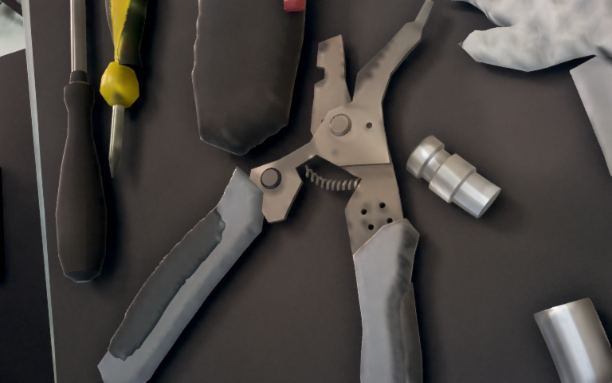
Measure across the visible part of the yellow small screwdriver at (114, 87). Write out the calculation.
True size ≈ 1.7 cm
Endpoints: (100, 87), (138, 89)
Apparent size = sqrt((138 - 100)^2 + (89 - 87)^2) = 38 px
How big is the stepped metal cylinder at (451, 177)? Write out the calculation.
True size ≈ 3.5 cm
Endpoints: (414, 149), (489, 206)
Apparent size = sqrt((489 - 414)^2 + (206 - 149)^2) = 94 px
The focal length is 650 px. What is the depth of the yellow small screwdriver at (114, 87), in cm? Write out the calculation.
Distance from the camera = focal length * true size / apparent size = 650 * 1.7 / 38 = 29.1 cm
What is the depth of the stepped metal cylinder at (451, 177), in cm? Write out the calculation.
Distance from the camera = focal length * true size / apparent size = 650 * 3.5 / 94 = 24.2 cm
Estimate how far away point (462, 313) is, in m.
0.246
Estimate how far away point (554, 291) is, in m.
0.238
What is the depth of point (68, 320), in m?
0.296
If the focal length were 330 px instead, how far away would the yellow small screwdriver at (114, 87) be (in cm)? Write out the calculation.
Distance from the camera = focal length * true size / apparent size = 330 * 1.7 / 38 = 14.8 cm
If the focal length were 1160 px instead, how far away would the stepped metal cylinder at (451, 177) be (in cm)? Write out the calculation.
Distance from the camera = focal length * true size / apparent size = 1160 * 3.5 / 94 = 43.2 cm
